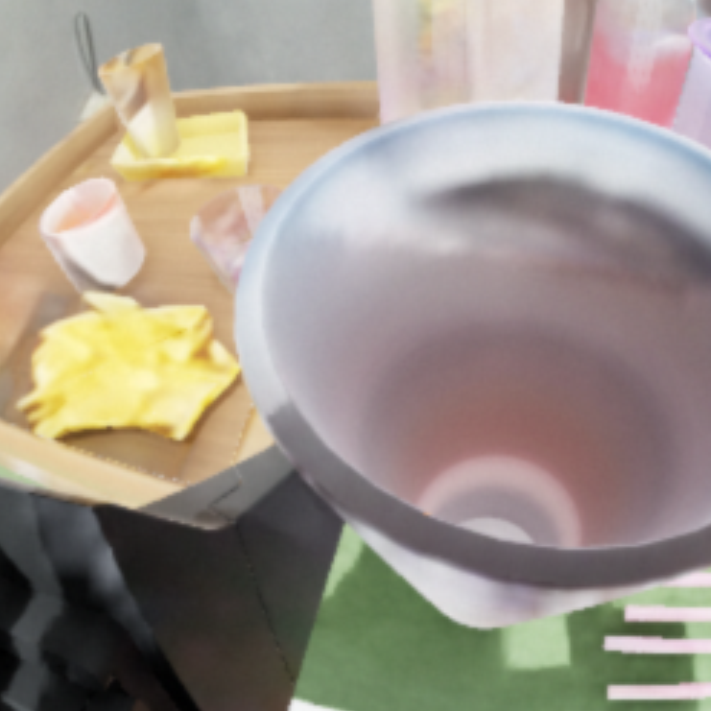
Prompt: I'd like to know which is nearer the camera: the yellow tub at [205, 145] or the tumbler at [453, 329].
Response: tumbler

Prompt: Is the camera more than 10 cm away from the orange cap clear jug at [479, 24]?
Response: yes

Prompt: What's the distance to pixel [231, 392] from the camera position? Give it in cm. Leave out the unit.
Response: 28.1

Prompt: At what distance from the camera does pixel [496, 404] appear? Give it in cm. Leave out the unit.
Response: 14.5

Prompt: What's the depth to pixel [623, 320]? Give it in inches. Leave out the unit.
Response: 4.0

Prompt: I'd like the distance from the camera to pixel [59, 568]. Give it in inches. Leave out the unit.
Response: 1.8

